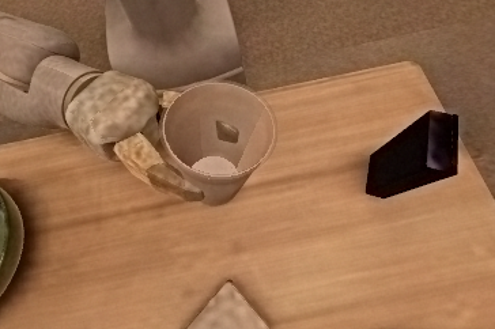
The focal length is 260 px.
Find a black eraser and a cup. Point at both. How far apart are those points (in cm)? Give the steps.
Black eraser: pixel (395, 163), depth: about 27.8 cm
Cup: pixel (206, 165), depth: about 32.2 cm
Offset in the image plane: about 20.4 cm
Depth offset = 32.2 - 27.8 = 4.4 cm
Straight-line distance = sqrt(offset in the image plane^2 + depth offset^2) = sqrt(20.4^2 + 4.4^2) = 20.9 cm
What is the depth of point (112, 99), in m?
0.265
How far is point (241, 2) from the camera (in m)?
1.104
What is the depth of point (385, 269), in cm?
31.0
